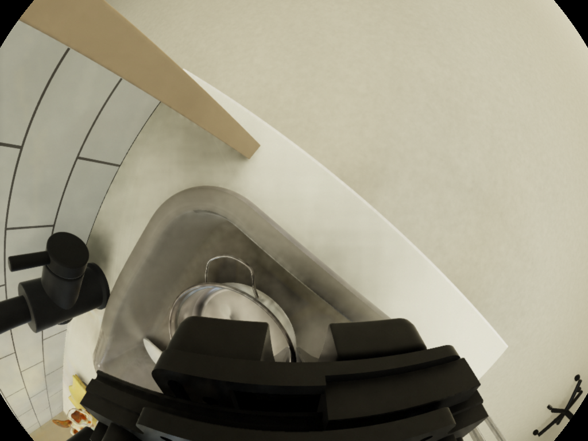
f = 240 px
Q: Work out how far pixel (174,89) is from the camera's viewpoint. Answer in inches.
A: Roughly 1.7in from the viewpoint.
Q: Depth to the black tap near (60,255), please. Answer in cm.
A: Somewhere near 8.0cm.
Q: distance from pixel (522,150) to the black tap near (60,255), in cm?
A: Just about 131.7cm.
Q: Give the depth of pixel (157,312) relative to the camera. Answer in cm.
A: It's 17.8cm away.
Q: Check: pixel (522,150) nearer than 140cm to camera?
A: Yep.
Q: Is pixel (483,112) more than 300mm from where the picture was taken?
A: Yep.
